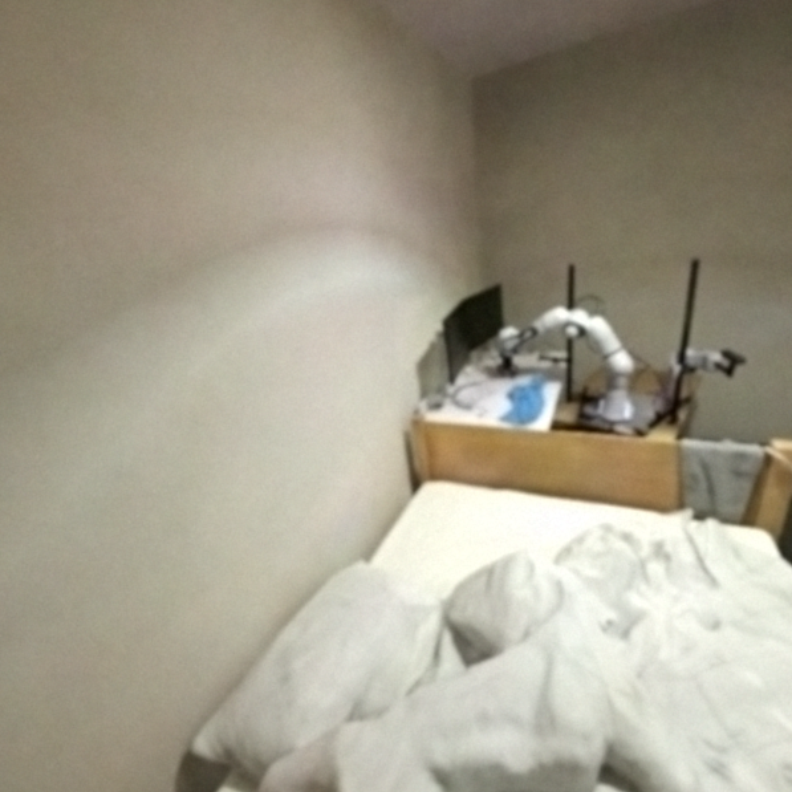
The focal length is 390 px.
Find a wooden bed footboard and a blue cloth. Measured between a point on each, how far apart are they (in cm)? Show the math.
Wooden bed footboard: at (557, 471), depth ≈ 189.8 cm
Blue cloth: at (524, 399), depth ≈ 218.8 cm
Gap in the image plane ≈ 35.6 cm
Depth gap = 218.8 − 189.8 = 29.0 cm
Straight-line distance = √(gap in the image plane² + depth gap²) = √(35.6² + 29.0²) = 45.9 cm
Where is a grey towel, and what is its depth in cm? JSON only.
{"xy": [717, 479], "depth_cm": 159.1}
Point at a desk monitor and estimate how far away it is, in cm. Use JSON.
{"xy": [457, 334], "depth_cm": 228.7}
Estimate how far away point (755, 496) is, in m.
1.591
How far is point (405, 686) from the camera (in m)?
1.159
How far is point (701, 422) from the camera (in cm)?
317.9
